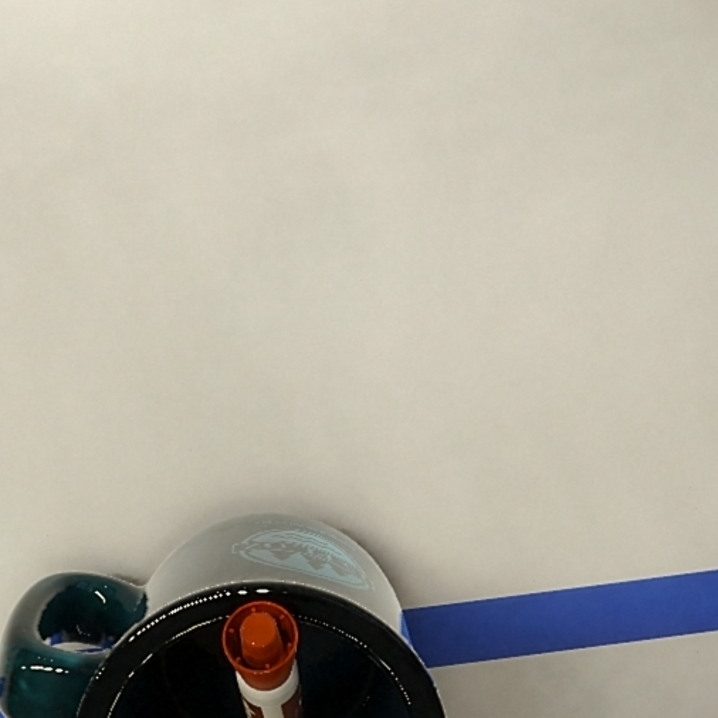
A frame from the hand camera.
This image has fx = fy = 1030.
- Need depth of the spot at pixel (x=691, y=356) from the camera.
[A] 21.0 cm
[B] 36.2 cm
- [B] 36.2 cm
- Hey, which is nearer the camera, the spot at pixel (x=33, y=670) or the spot at pixel (x=610, y=192)?
[A] the spot at pixel (x=610, y=192)
[B] the spot at pixel (x=33, y=670)
- [B] the spot at pixel (x=33, y=670)
- So is the spot at pixel (x=109, y=115) further from the camera than 20 cm, would you say?
[A] No
[B] Yes
- [B] Yes
- Along the viewing direction, how far away is the spot at pixel (x=693, y=61)?
[A] 35.0 cm
[B] 21.1 cm
- [A] 35.0 cm
- how far is it the spot at pixel (x=33, y=670) to the spot at pixel (x=610, y=192)
[A] 12.4 cm
[B] 45.4 cm
[C] 23.7 cm
- [C] 23.7 cm
- What depth would a depth sensor at the camera report for the spot at pixel (x=379, y=461)?
[A] 35.9 cm
[B] 20.4 cm
[C] 6.6 cm
[D] 11.6 cm
- [A] 35.9 cm
